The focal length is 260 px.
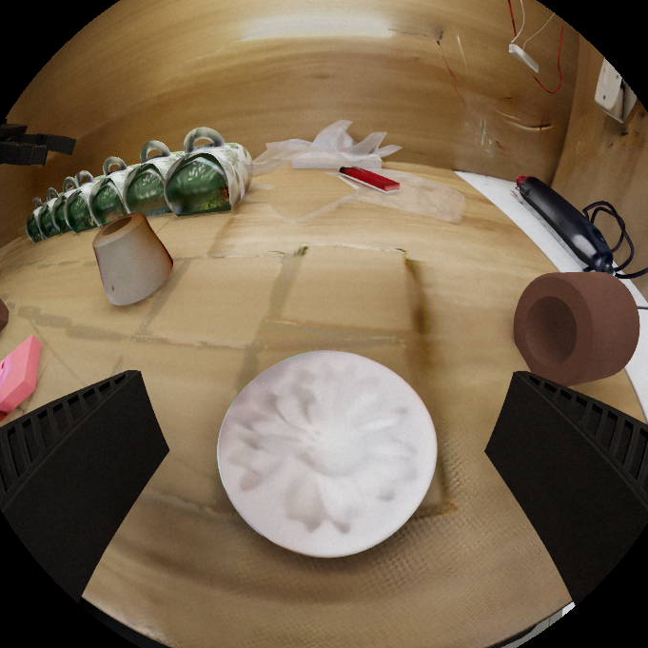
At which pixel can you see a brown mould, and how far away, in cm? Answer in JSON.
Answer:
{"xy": [565, 315], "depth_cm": 8.8}

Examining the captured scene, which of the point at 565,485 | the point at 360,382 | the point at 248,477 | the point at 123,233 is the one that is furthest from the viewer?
the point at 123,233

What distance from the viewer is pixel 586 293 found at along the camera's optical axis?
65 millimetres

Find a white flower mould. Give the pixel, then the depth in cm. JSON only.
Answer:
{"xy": [366, 440], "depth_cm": 7.2}

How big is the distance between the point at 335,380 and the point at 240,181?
21.4 centimetres

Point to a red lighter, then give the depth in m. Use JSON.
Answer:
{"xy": [382, 185], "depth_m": 0.224}

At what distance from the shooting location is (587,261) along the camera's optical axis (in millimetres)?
153

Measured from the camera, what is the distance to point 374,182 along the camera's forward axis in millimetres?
232

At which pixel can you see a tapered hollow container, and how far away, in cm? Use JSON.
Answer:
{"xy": [125, 262], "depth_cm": 11.5}

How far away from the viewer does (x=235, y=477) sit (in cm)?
6.1

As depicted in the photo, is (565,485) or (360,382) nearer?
(565,485)

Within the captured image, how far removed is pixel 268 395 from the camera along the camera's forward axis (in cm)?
7.9

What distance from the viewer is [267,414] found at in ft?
0.250

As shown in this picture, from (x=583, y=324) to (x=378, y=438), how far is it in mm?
91

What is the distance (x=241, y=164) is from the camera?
0.207 meters

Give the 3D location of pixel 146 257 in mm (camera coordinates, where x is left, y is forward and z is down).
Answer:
(104, 125, -38)

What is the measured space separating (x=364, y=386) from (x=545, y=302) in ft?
0.313

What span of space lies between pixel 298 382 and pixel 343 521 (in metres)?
0.045

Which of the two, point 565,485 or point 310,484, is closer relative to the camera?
point 565,485

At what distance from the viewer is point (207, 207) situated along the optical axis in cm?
20.7

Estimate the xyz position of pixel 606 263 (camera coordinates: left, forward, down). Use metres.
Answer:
(-0.255, 0.131, -0.053)
